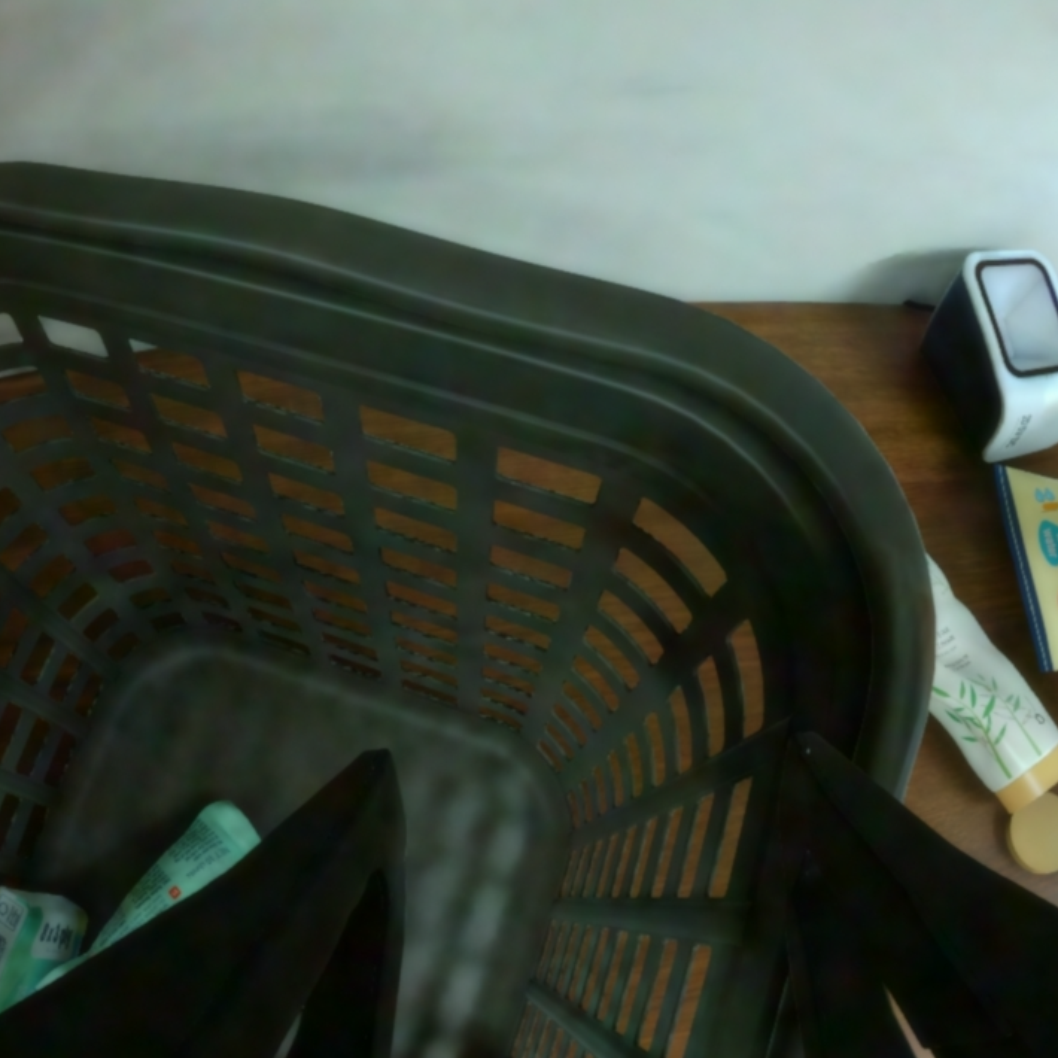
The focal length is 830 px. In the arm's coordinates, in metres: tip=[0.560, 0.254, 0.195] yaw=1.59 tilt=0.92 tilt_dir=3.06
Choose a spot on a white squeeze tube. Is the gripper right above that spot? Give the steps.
White squeeze tube: pixel (973, 702)
Where the gripper would land: (516, 878)
Offset right in the picture ≈ 0.233 m
Offset up in the picture ≈ 0.076 m
Picture right, in the arm's axes = (cos(yaw), sin(yaw)) = (cos(1.59), sin(1.59)) = (-0.019, 1.000)
Picture up, in the arm's axes = (-sin(yaw), cos(yaw)) = (-1.000, -0.019)
Move = offset right * picture right + offset up * picture up = 0.233 * (-0.019, 1.000) + 0.076 * (-1.000, -0.019) = (-0.080, 0.232) m
Goal = tip + move = (0.560, 0.254) + (-0.080, 0.232) = (0.480, 0.486) m
Length of the move = sqrt((-0.080)^2 + 0.232^2) = 0.245 m
Lined up (within 0.02 m)? 0.245 >= 0.02, so no
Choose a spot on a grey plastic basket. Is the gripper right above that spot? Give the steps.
Grey plastic basket: pixel (331, 294)
Where the gripper would land: (516, 878)
Offset right in the picture ≈ -0.049 m
Offset up in the picture ≈ 0.103 m
Picture right, in the arm's axes = (cos(yaw), sin(yaw)) = (cos(1.59), sin(1.59)) = (-0.019, 1.000)
Picture up, in the arm's axes = (-sin(yaw), cos(yaw)) = (-1.000, -0.019)
Move = offset right * picture right + offset up * picture up = -0.049 * (-0.019, 1.000) + 0.103 * (-1.000, -0.019) = (-0.102, -0.051) m
Goal = tip + move = (0.560, 0.254) + (-0.102, -0.051) = (0.458, 0.203) m
Length of the move = sqrt((-0.102)^2 + (-0.051)^2) = 0.114 m
Lined up (within 0.02 m)? 0.114 >= 0.02, so no
